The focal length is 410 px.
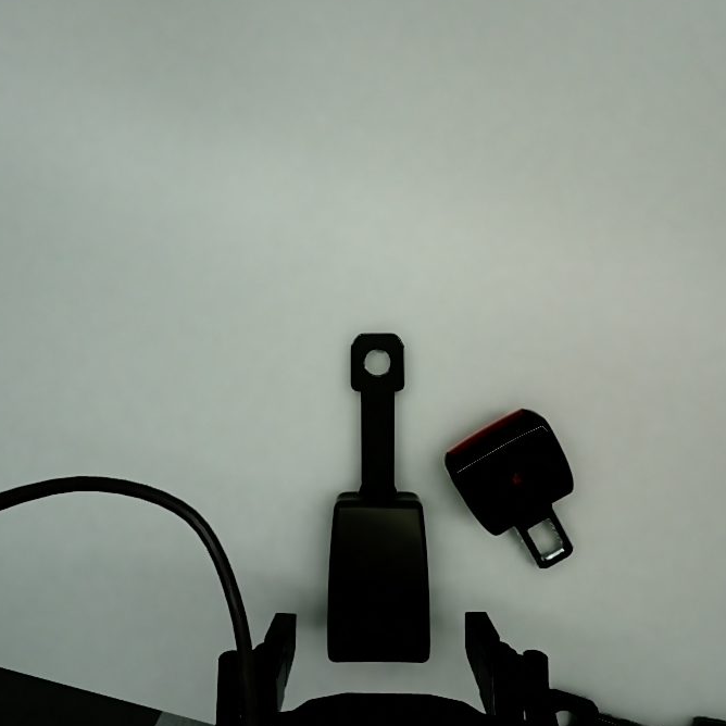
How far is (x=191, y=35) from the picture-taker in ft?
0.698

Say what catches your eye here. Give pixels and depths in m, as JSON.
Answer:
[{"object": "black seat belt buckle", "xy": [385, 538], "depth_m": 0.200}]

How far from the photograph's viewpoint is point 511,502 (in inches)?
7.66

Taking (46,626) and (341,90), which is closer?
(341,90)

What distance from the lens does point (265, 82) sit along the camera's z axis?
214mm

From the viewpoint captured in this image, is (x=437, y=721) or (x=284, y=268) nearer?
(x=437, y=721)

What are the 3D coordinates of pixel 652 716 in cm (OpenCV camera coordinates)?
(15.8, 19.3, 23.0)

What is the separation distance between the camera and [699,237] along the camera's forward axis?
214 millimetres

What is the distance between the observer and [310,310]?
22.0 cm

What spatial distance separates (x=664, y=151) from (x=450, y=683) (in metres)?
0.307

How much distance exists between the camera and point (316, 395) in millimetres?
223

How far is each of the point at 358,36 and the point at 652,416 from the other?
255 mm

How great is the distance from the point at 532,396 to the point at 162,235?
21.6 cm

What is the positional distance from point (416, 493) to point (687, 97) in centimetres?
25.3

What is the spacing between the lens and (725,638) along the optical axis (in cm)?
22.6

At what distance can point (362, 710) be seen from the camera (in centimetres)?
11.7

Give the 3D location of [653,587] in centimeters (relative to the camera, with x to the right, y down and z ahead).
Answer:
(15.8, 12.1, 22.5)

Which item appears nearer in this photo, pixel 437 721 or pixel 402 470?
pixel 437 721
